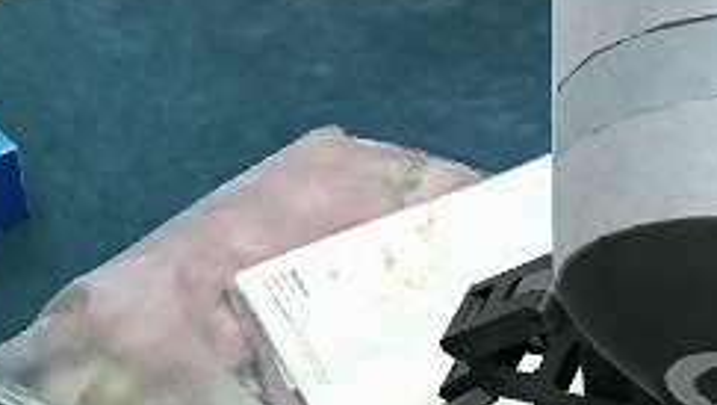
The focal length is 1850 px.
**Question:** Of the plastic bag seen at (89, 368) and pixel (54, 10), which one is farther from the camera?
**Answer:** Pixel (54, 10)

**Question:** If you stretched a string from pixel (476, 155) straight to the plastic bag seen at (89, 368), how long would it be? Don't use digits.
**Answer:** Twenty-nine centimetres

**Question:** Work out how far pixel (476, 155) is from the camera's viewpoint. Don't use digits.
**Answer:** One hundred nine centimetres

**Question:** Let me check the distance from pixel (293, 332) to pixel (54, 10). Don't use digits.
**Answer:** Forty-three centimetres

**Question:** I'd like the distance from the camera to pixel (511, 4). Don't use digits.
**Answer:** One hundred twenty-three centimetres

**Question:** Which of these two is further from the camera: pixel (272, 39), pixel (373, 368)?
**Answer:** Pixel (272, 39)

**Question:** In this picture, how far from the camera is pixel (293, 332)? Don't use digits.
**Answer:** Ninety-two centimetres

